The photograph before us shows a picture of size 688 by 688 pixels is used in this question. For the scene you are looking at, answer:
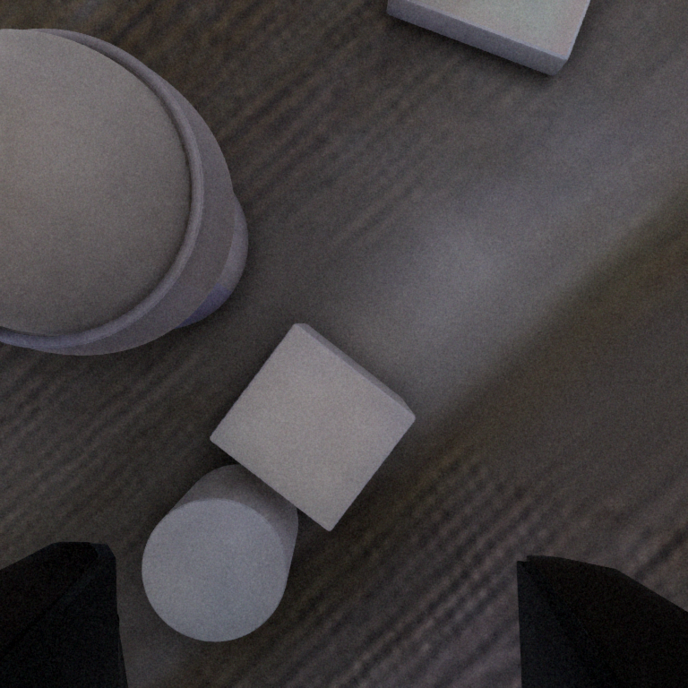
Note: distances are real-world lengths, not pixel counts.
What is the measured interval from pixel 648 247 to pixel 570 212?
0.067ft

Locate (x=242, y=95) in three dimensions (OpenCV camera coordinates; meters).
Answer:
(-0.024, -0.059, 0.147)

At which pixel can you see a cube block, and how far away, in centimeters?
[306,391], 11.9 centimeters

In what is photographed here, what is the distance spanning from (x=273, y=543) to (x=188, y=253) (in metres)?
0.06

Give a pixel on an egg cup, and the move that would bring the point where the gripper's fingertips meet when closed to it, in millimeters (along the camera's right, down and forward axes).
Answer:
[204,288], offset (-20, -48, 21)

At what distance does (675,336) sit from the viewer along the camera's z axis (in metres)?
0.15

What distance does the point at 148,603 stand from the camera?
0.15 m

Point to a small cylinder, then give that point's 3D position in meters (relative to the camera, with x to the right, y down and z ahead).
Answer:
[236, 573], at (-0.021, 0.045, 0.121)

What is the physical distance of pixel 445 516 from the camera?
0.15 metres

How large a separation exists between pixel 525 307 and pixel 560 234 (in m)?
0.02

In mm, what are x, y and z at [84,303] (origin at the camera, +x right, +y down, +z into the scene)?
(-35, -6, 83)

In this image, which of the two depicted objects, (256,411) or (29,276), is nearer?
(29,276)

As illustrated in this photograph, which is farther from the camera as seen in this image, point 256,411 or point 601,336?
point 601,336

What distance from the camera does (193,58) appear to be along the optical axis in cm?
14.7

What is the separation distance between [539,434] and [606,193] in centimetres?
6.0

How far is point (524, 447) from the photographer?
0.490ft

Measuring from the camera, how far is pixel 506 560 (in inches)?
5.92

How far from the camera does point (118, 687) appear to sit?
7.7 centimetres

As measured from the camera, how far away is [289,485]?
120 millimetres

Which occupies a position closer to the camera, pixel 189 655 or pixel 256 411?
pixel 256 411
